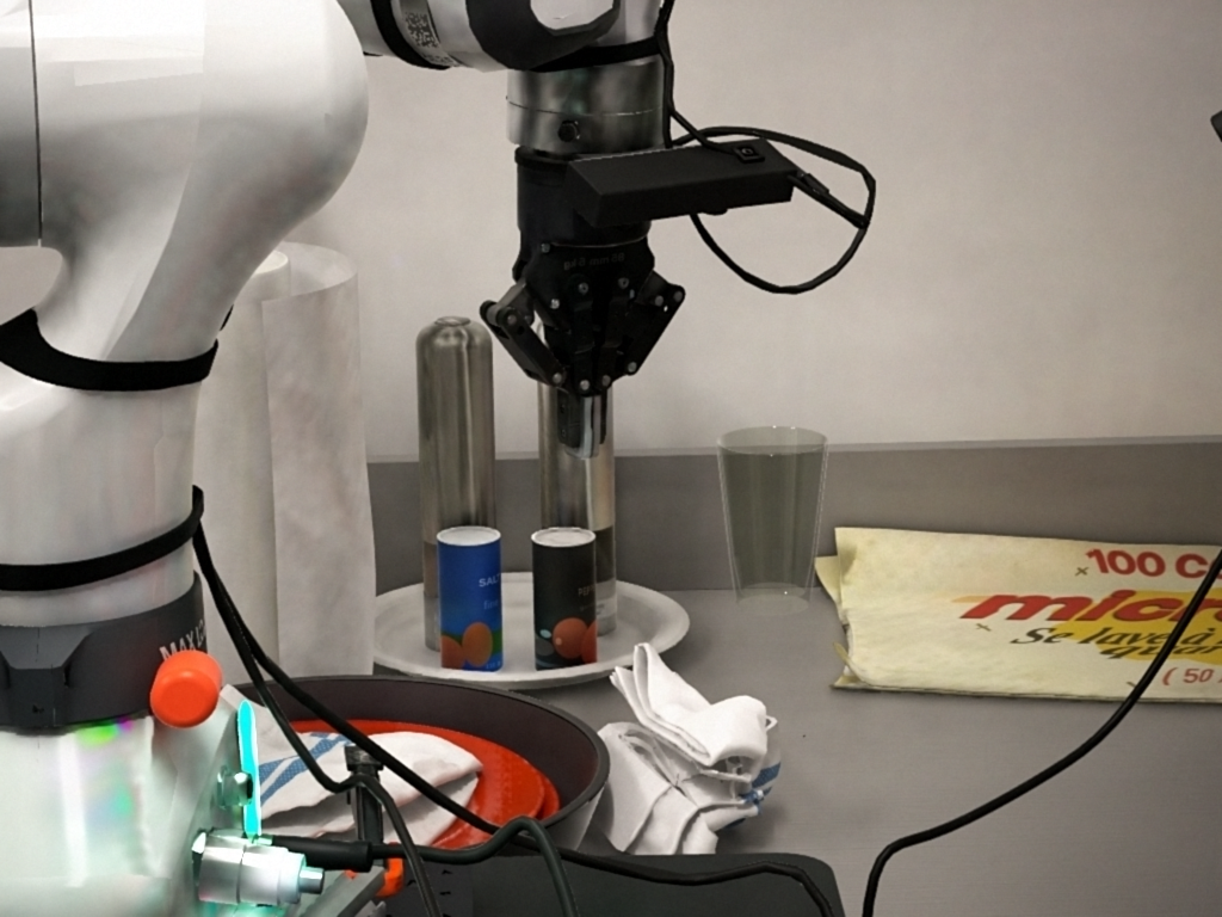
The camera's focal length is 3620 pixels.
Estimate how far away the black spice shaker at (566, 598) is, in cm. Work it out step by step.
Physical size ≈ 4.1 cm
Edges: (533, 599), (596, 598)
Size in the image = sqrt((596 - 533)^2 + (599 - 598)^2) = 63 px
Depth = focal length * physical size / size in the image = 3620 * 4.1 / 63 = 235.6 cm
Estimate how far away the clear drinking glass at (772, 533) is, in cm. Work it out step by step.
Physical size ≈ 13.2 cm
Edges: (772, 426), (772, 615)
Size in the image = 615 - 426 = 189 px
Depth = focal length * physical size / size in the image = 3620 * 13.2 / 189 = 252.8 cm
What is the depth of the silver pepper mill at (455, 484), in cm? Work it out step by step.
Physical size ≈ 5.0 cm
Edges: (420, 485), (496, 483)
Size in the image = sqrt((496 - 420)^2 + (485 - 483)^2) = 76 px
Depth = focal length * physical size / size in the image = 3620 * 5.0 / 76 = 238.2 cm
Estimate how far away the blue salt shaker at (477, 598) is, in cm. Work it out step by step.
Physical size ≈ 4.1 cm
Edges: (439, 600), (502, 598)
Size in the image = sqrt((502 - 439)^2 + (600 - 598)^2) = 63 px
Depth = focal length * physical size / size in the image = 3620 * 4.1 / 63 = 235.6 cm
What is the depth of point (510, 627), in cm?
243.9
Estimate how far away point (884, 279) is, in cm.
248.8
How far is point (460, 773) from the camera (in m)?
2.048
